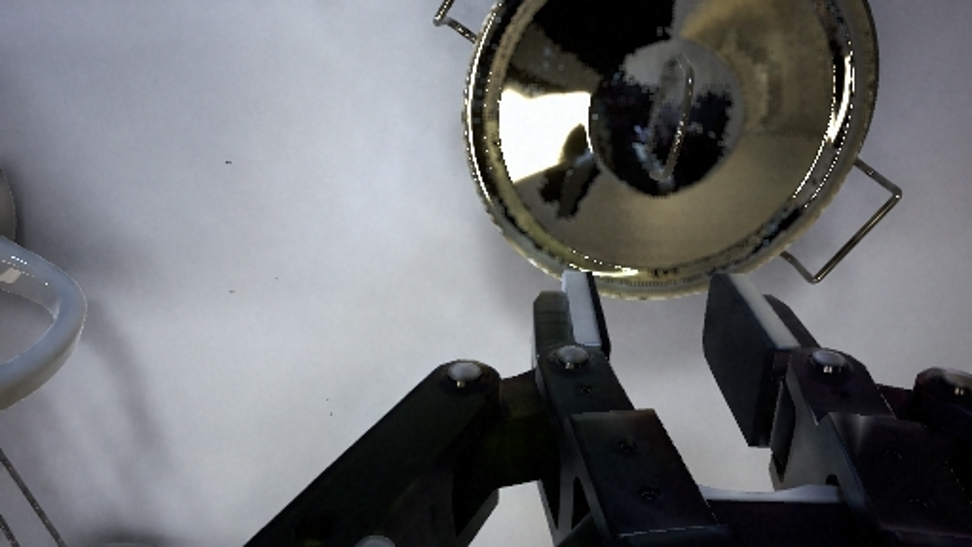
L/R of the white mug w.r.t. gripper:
left
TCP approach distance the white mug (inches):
2.0
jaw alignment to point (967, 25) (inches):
right 3.8, up 2.2
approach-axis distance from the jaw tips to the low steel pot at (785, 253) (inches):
1.6
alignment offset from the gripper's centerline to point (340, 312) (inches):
left 3.5, down 1.5
